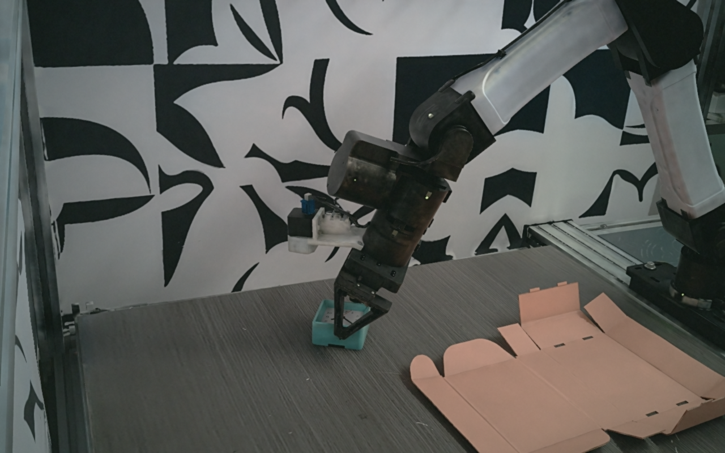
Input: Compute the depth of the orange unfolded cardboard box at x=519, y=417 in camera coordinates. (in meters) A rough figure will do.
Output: Its depth is about 0.76 m.
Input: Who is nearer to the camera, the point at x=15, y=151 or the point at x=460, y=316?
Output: I'd say the point at x=15, y=151.
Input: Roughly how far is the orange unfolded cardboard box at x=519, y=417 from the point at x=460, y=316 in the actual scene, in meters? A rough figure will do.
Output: About 0.21 m.
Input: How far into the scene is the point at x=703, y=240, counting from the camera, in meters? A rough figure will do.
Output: 0.90 m or so.
